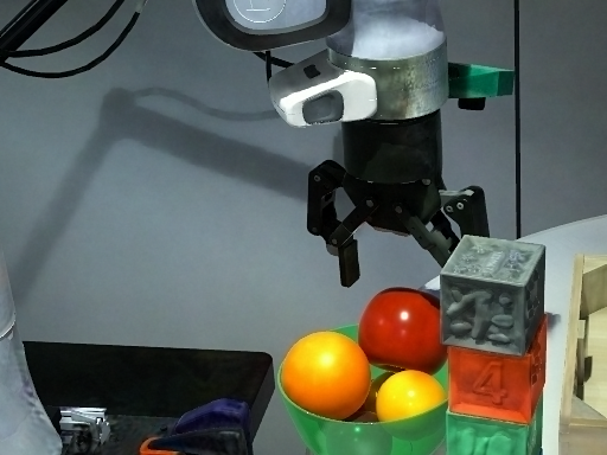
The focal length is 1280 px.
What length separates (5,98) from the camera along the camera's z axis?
1.890 metres

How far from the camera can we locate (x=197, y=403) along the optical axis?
128.6cm

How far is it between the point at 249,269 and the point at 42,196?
1.105 ft

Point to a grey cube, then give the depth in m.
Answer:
[493, 269], 0.787 m

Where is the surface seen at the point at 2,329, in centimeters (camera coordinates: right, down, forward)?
(-24.7, 8.4, 105.0)

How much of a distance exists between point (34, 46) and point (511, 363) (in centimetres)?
120.8

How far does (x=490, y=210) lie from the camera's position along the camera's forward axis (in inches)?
71.26

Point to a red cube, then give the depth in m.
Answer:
[487, 380], 0.817 m

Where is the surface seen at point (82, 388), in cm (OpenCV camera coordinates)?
(-23.0, 16.7, 133.0)

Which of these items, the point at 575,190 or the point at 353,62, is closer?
the point at 353,62

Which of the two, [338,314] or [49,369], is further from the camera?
[338,314]

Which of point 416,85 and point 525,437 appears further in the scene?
point 416,85

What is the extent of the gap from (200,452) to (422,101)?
431 millimetres

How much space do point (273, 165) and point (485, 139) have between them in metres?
0.308

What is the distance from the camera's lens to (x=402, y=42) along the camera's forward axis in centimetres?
89.4

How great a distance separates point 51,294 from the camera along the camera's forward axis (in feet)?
6.675

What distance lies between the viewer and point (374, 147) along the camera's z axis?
0.938m

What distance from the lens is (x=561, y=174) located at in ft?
5.786

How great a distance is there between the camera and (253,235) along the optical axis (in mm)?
1909
